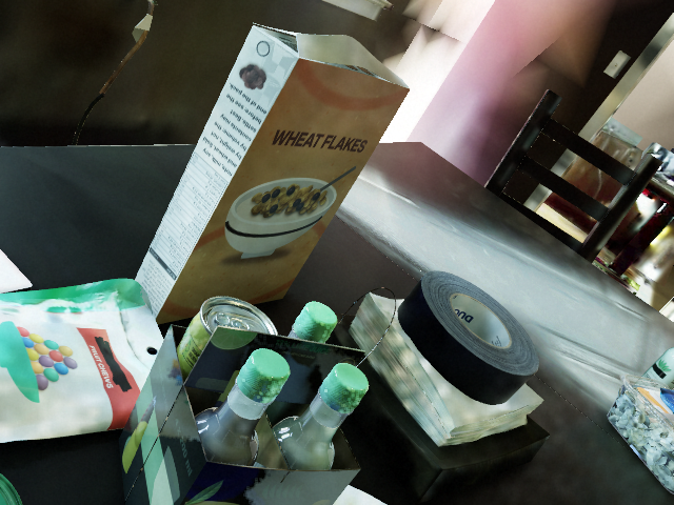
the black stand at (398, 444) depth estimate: 590 millimetres
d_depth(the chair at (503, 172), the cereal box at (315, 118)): 1353 millimetres
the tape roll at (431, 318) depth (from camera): 622 millimetres
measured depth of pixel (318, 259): 883 millimetres
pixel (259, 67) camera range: 494 millimetres
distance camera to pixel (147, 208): 759 millimetres
